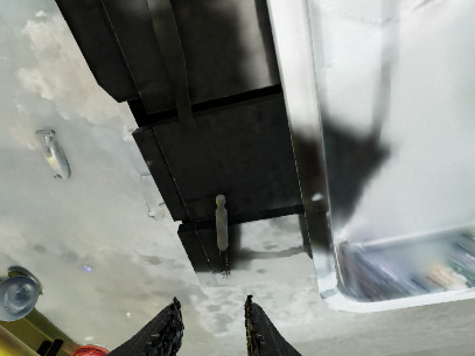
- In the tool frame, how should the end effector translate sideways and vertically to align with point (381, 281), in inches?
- Right: 4.5 in; down: 1.1 in.
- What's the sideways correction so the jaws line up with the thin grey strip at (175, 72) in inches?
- Left: 0.9 in.
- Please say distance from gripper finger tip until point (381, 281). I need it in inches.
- 5.1 in.
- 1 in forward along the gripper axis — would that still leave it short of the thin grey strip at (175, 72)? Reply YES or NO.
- YES.
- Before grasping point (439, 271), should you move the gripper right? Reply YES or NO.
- YES.
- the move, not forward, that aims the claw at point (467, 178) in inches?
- Right: 6.3 in; up: 1.8 in.
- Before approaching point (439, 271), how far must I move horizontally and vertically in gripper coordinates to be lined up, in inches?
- Right: 5.9 in; down: 0.7 in.
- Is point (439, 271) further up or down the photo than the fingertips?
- Up.
